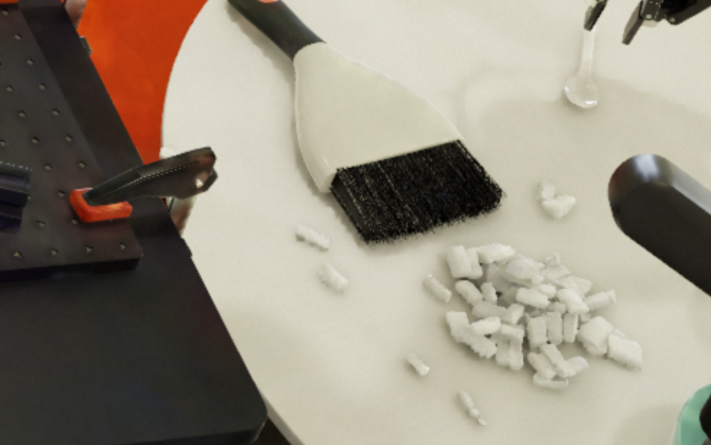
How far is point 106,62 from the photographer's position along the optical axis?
103.28 inches

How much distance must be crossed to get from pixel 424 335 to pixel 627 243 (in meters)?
0.242

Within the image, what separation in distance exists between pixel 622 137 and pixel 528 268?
0.919 feet

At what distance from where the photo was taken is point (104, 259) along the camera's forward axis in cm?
179.4

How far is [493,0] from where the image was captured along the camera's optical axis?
2372 mm

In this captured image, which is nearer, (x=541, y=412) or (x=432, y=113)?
(x=541, y=412)

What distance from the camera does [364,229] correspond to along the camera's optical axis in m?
2.076

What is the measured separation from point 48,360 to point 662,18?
2.400ft

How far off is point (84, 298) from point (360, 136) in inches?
16.09

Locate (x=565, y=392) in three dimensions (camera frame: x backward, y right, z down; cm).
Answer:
(-204.5, 15.8, 12.7)

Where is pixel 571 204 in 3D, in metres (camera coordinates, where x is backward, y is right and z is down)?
(-2.193, 0.174, -0.014)

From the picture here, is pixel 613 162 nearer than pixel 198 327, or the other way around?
pixel 198 327

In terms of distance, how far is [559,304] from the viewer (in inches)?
82.04

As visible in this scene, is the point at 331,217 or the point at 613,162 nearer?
the point at 331,217

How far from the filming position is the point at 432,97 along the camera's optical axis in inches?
88.43

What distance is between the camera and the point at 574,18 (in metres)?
2.395

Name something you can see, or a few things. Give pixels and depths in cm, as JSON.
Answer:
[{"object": "small white utensil", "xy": [584, 98], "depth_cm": 231.1}]

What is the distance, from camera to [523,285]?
2.093 metres
